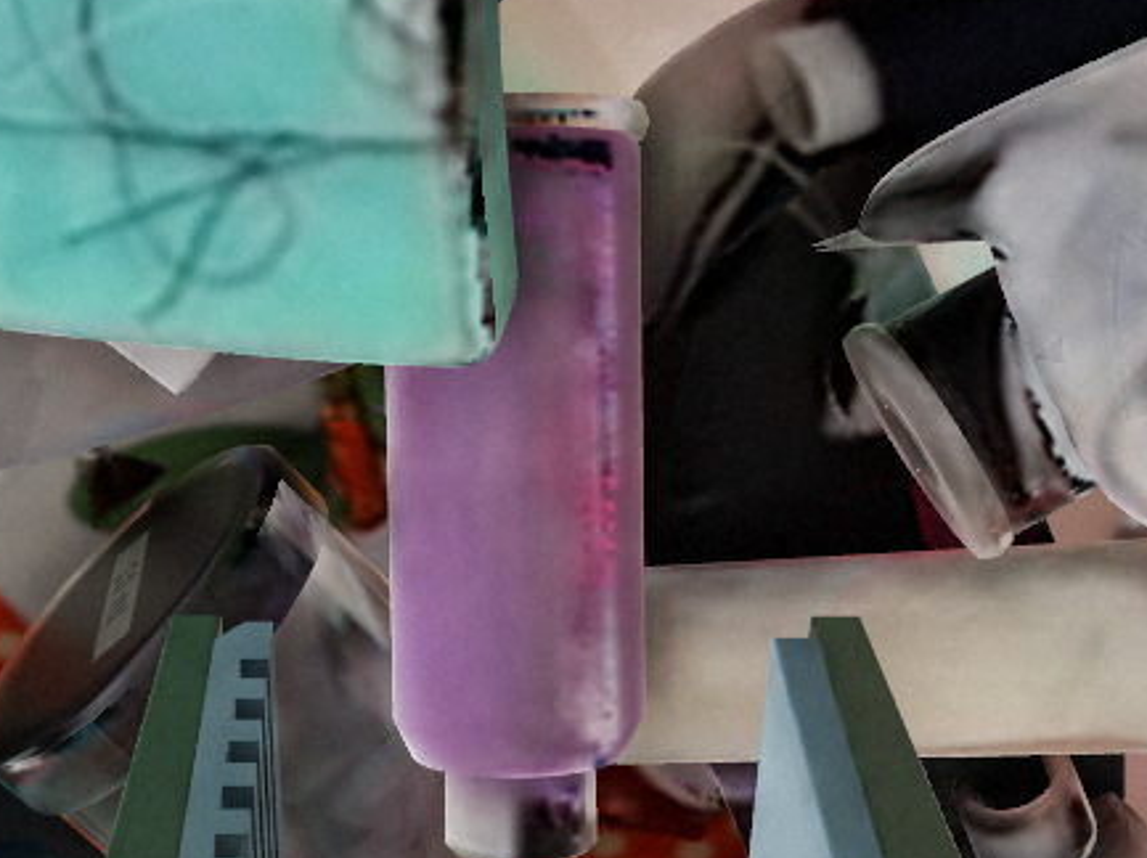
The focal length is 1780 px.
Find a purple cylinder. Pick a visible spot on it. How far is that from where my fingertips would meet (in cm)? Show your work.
Where the fingertips would meet: pixel (513, 751), depth ≈ 13.2 cm
Purple cylinder: pixel (494, 647), depth ≈ 15.7 cm
Ahead = object depth − fingertip depth = 15.7 − 13.2 = 2.5 cm
Right of the fingertips ≈ 0.0 cm
Down from the fingertips ≈ -0.1 cm
Distance = √(ahead² + right² + down²) = √(2.5² + 0.0² + (-0.1)²) = 2.5 cm
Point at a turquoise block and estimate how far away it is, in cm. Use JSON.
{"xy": [99, 86], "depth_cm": 13.8}
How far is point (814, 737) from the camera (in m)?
0.118
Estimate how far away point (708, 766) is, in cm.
21.5
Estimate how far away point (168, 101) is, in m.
0.138
